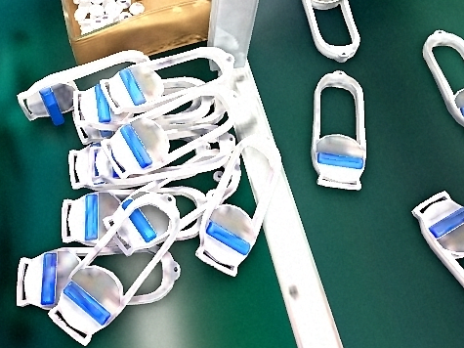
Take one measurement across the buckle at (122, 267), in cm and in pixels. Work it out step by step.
Real span: about 5.6 cm
Edges: (95, 244), (142, 283)
Span in pixels = sqrt((142 - 95)^2 + (283 - 244)^2) = 61 px
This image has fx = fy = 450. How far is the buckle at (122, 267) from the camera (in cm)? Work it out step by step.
Distance from the camera = focal length * real span / span in pixels = 450 * 5.6 / 61 = 41.3 cm
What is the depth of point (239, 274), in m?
0.443
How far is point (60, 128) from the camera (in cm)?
51.9
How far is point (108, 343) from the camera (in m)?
0.412
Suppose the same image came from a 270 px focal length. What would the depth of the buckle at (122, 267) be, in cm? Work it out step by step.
Distance from the camera = focal length * real span / span in pixels = 270 * 5.6 / 61 = 24.8 cm
